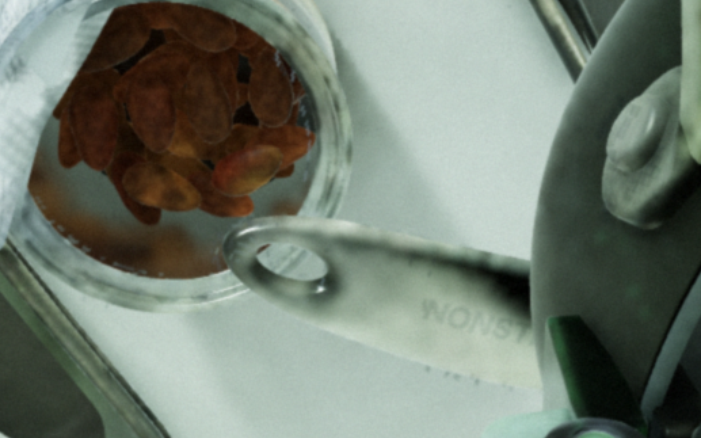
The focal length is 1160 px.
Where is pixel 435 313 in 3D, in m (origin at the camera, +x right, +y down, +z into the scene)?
(0.018, 0.019, 0.237)

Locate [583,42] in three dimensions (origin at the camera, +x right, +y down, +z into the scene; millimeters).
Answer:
(68, -52, 337)

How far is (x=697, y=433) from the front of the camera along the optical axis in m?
0.122

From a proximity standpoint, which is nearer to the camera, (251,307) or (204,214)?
(204,214)

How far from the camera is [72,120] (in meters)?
0.300

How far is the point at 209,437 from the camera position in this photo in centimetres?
38.3

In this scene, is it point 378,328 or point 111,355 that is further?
point 111,355

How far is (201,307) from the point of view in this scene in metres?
0.289

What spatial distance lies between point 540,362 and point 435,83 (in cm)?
16.0

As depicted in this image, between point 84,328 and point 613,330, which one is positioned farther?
point 84,328

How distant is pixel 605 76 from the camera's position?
0.172 metres

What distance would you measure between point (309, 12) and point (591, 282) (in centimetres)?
16.1

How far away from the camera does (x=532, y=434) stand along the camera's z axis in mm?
134

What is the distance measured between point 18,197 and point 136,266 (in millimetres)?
39

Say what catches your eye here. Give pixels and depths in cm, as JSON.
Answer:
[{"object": "grey frying pan", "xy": [464, 315], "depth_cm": 23.8}, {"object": "almond", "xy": [143, 178], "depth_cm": 30.6}]

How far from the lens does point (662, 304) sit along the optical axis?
13.3 centimetres

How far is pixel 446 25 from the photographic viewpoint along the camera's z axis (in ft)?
1.084

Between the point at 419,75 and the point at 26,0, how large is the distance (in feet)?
0.388
